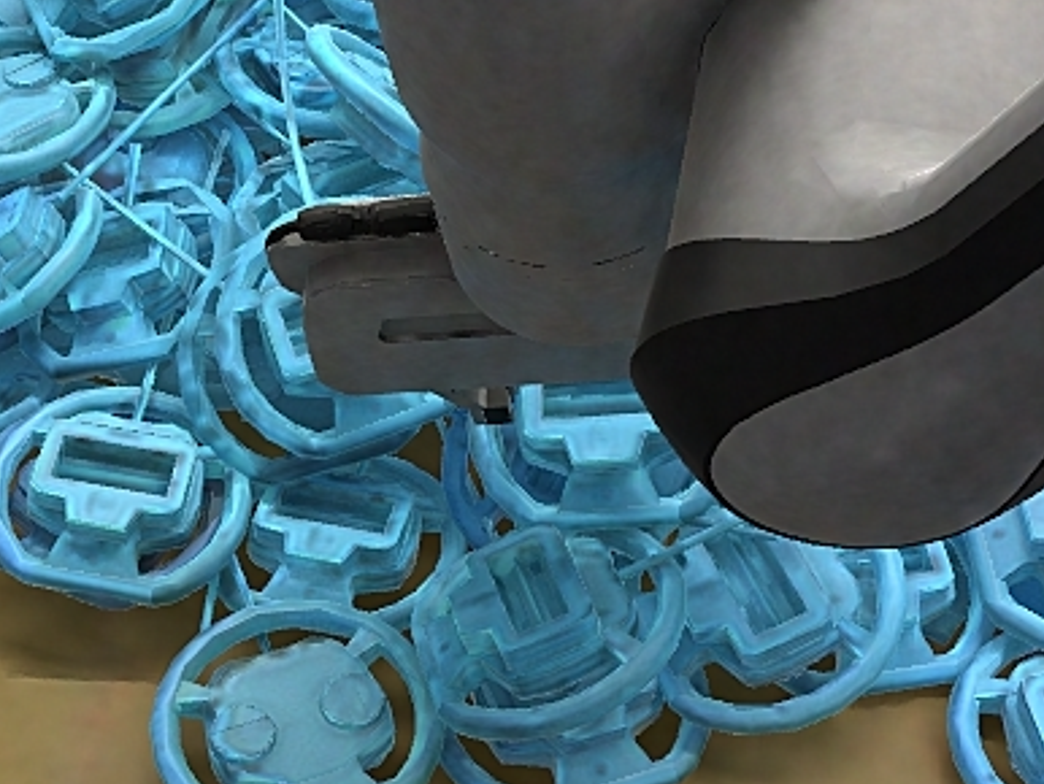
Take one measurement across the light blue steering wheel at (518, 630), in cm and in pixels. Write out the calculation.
True size ≈ 10.4 cm
Opposite edges: (411, 634), (684, 626)
Size in the image = √((684 - 411)² + (634 - 626)²) = 273 px
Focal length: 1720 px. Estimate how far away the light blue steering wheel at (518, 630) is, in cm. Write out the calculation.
Distance from the camera = focal length · true size / size in the image = 1720 · 10.4 / 273 = 65.5 cm
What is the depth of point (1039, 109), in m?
0.297
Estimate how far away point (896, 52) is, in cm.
35.7
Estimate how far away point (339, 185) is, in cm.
72.0
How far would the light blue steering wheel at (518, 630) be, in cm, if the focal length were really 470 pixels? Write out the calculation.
Distance from the camera = focal length · true size / size in the image = 470 · 10.4 / 273 = 17.9 cm
